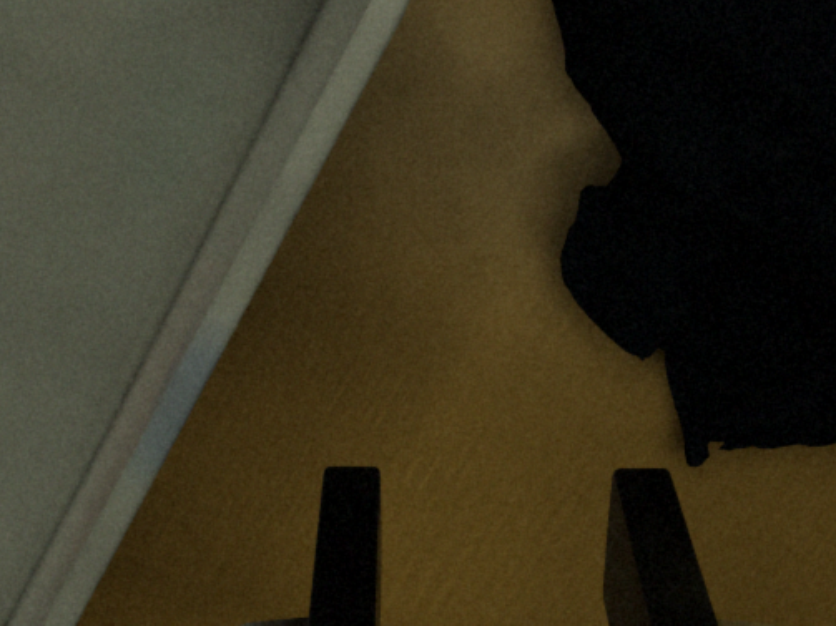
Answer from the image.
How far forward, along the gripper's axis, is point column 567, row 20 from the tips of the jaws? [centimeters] 22.8 centimeters
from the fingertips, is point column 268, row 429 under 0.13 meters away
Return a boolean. false
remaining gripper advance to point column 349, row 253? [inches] 9.1 inches
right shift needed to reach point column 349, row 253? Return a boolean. false
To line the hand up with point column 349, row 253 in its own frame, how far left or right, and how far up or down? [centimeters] 2.8 centimeters to the left / 6.9 centimeters down
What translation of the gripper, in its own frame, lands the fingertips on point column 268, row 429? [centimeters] 5.7 centimeters to the left / 13.2 centimeters down / 22.5 centimeters forward
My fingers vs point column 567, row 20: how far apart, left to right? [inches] 1.5 inches to the right
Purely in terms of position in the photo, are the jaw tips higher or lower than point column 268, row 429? lower
